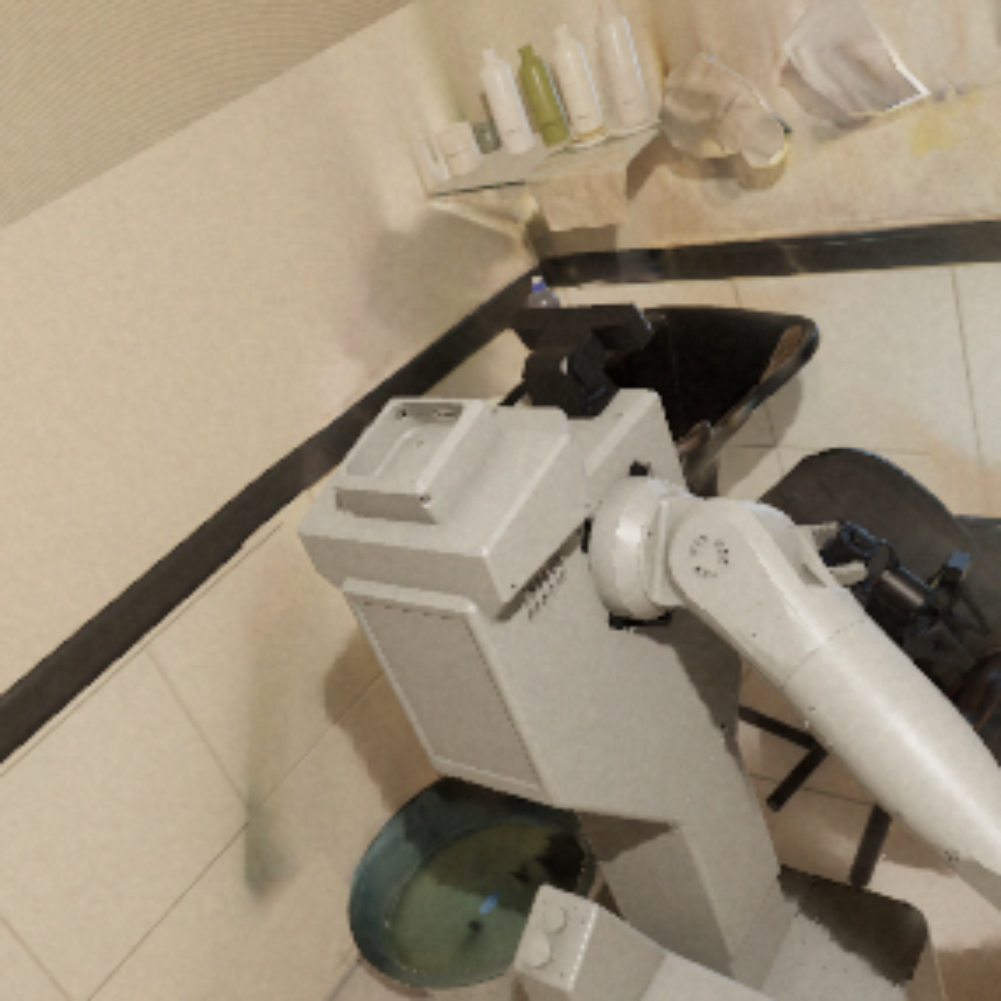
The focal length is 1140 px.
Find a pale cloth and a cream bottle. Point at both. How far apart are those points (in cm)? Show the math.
Pale cloth: pixel (722, 113), depth ≈ 193.0 cm
Cream bottle: pixel (575, 78), depth ≈ 205.1 cm
Difference in the image plane ≈ 25.9 cm
Depth difference = 205.1 − 193.0 = 12.1 cm
Straight-line distance = √(difference in the image plane² + depth difference²) = √(25.9² + 12.1²) = 28.6 cm
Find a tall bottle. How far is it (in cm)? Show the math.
Pixel: (610, 40)
Opposite edges: (604, 0), (636, 125)
Span in pixels = √((636 − 604)² + (125 − 0)²) = 129 px
Actual span ≈ 22.0 cm
Distance = focal length × actual span ÷ span in pixels = 1140 × 22.0 ÷ 129 = 194.4 cm
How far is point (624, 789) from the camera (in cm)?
127.5
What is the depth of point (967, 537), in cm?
188.8
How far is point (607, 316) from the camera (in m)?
1.265
